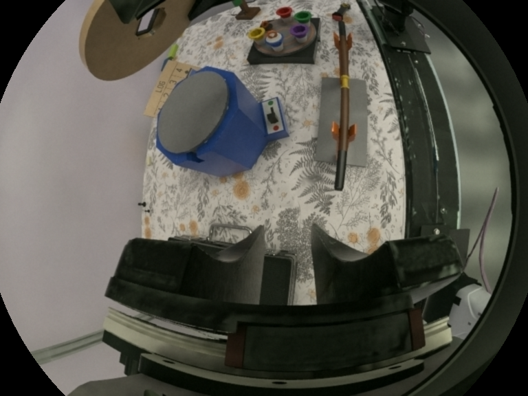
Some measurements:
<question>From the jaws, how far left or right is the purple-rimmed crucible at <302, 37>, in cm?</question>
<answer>Best guess: 4.3 centimeters to the right.</answer>
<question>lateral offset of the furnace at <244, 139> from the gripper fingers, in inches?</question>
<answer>Estimate: 2.6 inches to the left.</answer>
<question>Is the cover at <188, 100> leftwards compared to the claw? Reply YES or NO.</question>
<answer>YES</answer>
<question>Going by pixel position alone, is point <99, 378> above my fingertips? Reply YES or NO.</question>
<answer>NO.</answer>
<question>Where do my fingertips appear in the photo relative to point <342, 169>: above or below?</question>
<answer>In the photo, the fingertips are below point <342, 169>.</answer>
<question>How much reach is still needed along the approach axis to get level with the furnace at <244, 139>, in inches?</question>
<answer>8.2 inches ahead.</answer>
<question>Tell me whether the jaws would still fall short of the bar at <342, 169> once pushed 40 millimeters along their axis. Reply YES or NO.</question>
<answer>YES</answer>
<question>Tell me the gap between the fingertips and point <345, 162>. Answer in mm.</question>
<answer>Point <345, 162> is 126 millimeters away.</answer>
